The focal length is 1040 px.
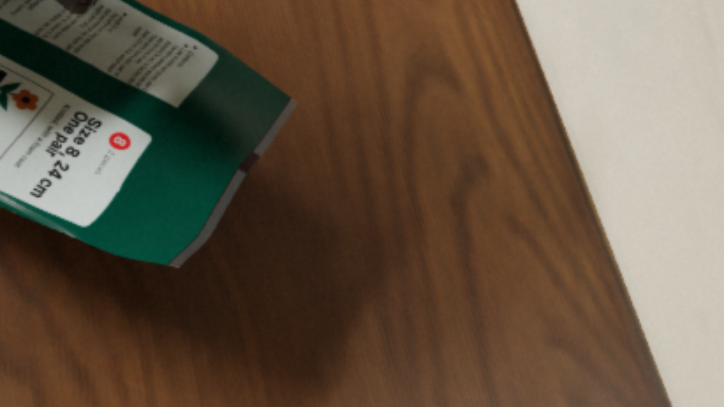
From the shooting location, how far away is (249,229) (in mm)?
539

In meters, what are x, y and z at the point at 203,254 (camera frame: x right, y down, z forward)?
(-0.080, 0.026, 0.521)

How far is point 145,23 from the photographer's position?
0.492 metres

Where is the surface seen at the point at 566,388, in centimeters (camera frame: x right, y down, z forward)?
(10.9, 9.9, 55.2)

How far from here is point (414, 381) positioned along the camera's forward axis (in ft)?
1.714

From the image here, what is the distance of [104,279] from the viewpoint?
1.623 ft

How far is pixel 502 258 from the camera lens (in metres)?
0.586

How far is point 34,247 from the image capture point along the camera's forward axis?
1.612 ft

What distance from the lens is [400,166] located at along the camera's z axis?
597 mm

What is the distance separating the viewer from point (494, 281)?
0.575 meters

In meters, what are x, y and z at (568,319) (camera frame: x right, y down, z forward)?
(0.114, 0.065, 0.578)

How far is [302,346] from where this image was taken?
51.2cm
